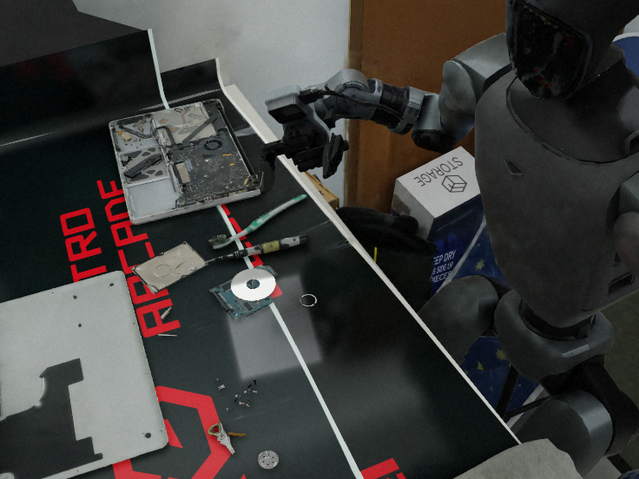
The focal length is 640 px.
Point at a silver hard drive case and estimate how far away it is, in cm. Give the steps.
Location: (161, 278)
Edge pixels: (142, 281), (196, 252)
Size in the image = √((196 − 142)² + (281 − 252)²) = 61 px
Real size ≈ 9.8 cm
Depth = focal length × real size ÷ size in the image = 640 × 9.8 ÷ 61 = 102.8 cm
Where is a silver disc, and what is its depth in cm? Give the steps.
Location: (265, 289)
Edge pixels: (231, 284), (275, 284)
Size in the image = 275 − 231 = 44 px
Real size ≈ 6.4 cm
Depth = focal length × real size ÷ size in the image = 640 × 6.4 ÷ 44 = 93.1 cm
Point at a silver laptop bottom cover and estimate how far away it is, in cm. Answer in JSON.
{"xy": [74, 368], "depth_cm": 84.4}
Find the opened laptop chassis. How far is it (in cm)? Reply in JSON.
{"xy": [225, 160], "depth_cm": 112.0}
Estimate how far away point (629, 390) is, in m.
1.067
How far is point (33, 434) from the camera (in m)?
0.777
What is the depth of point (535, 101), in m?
0.620
